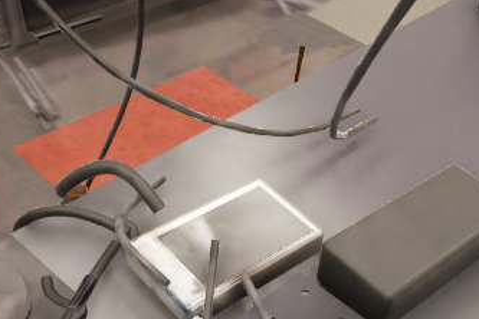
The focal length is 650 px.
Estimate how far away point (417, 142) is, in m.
0.459
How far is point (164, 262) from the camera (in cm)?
33.4
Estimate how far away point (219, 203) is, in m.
0.369
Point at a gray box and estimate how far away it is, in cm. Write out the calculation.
Position in the image: (438, 250)
Edge pixels: (387, 202), (447, 283)
Apparent span = sqrt((447 - 387)**2 + (283 - 202)**2) = 101 px
Real span ~ 5.6 cm
Depth = focal length * real span / apparent span = 650 * 5.6 / 101 = 36.0 cm
